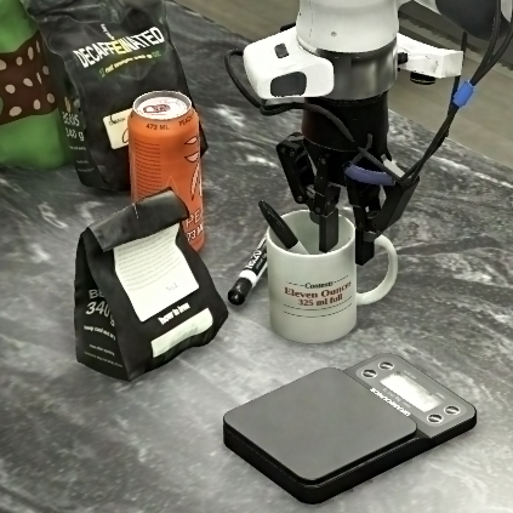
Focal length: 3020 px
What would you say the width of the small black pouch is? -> About 0.13 m
